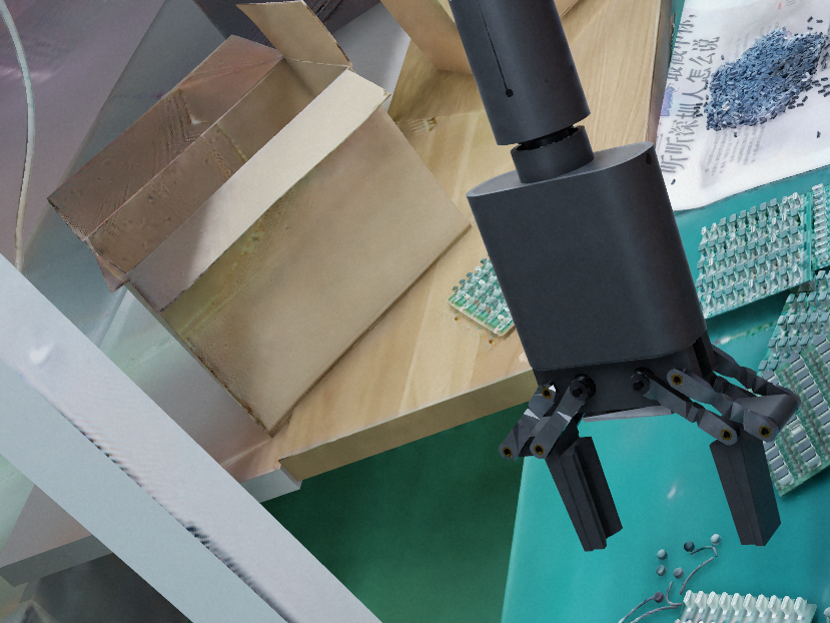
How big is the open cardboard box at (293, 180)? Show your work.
Actual span ≈ 23.3 cm
Edge pixels: (157, 320), (383, 89)
Span in the image = √((383 - 157)² + (320 - 89)²) = 323 px
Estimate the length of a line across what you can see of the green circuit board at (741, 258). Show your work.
Actual span ≈ 8.1 cm
Edge pixels: (697, 275), (810, 233)
Span in the image = √((810 - 697)² + (275 - 233)²) = 121 px
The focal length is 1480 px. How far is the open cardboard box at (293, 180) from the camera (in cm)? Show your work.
Depth = focal length × actual span / span in the image = 1480 × 23.3 / 323 = 106.8 cm
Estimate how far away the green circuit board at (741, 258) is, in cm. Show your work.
Depth = focal length × actual span / span in the image = 1480 × 8.1 / 121 = 99.1 cm
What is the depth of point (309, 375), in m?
1.135
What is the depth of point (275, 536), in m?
0.658
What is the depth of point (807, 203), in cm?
97.2
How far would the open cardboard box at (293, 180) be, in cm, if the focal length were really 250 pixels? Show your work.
Depth = focal length × actual span / span in the image = 250 × 23.3 / 323 = 18.0 cm
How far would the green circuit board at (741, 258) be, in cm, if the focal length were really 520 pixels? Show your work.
Depth = focal length × actual span / span in the image = 520 × 8.1 / 121 = 34.8 cm
